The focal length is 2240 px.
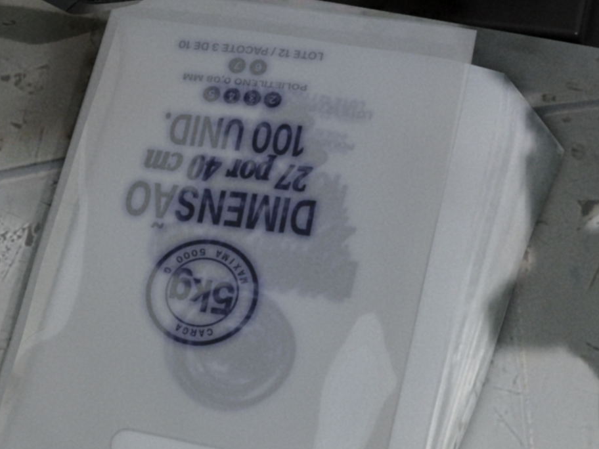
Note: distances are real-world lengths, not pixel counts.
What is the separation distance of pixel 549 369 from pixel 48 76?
44.7 centimetres

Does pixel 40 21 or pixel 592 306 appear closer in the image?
pixel 592 306

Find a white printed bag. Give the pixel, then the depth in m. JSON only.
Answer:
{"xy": [273, 135], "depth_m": 1.573}

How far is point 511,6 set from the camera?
6.923 feet

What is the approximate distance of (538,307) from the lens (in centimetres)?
152.0

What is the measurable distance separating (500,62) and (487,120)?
0.061 m

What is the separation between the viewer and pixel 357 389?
148.2 cm

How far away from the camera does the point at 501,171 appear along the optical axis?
5.071 ft

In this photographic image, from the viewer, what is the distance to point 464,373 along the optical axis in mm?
1493

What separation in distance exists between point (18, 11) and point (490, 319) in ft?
1.486

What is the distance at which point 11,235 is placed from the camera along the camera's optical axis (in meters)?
1.625

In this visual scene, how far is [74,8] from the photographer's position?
158.9cm

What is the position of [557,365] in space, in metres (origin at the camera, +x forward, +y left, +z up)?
(1.500, -0.173, -0.094)

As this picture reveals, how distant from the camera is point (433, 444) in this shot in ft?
4.822

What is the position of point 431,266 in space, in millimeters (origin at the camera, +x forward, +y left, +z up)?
(1512, -89, -29)

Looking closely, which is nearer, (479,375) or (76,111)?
(479,375)

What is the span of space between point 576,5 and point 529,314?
2.112 ft
